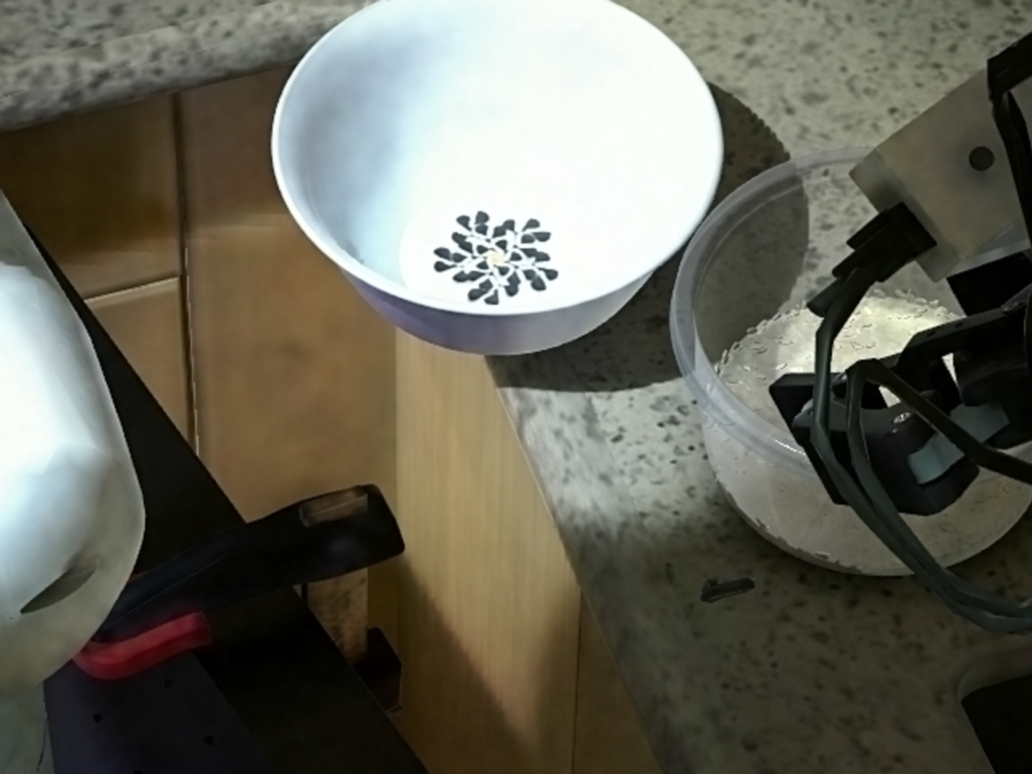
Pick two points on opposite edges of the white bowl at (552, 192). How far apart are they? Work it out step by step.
Actual size ≈ 14.5 cm
Opposite edges: (276, 177), (720, 177)
Size in pixels = 720 - 276 = 444 px
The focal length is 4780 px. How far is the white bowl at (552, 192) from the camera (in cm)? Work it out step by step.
Distance from the camera = focal length · actual size / size in pixels = 4780 · 14.5 / 444 = 156.1 cm
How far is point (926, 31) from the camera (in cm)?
170.0
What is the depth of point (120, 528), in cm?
107.9
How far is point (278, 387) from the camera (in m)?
1.896
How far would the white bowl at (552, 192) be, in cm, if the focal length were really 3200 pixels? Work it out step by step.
Distance from the camera = focal length · actual size / size in pixels = 3200 · 14.5 / 444 = 104.5 cm
